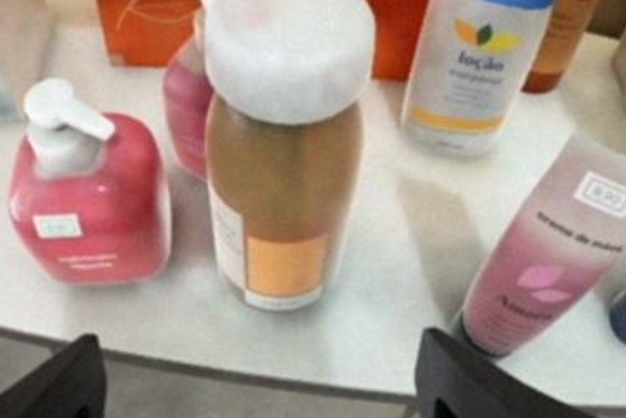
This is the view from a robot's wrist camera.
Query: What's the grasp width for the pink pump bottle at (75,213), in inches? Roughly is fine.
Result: 3 in
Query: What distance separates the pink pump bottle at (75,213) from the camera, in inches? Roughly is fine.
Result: 9 in
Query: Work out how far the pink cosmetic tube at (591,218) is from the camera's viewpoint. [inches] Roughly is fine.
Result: 6 in
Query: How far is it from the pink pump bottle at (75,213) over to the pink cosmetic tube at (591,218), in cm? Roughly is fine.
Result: 19 cm
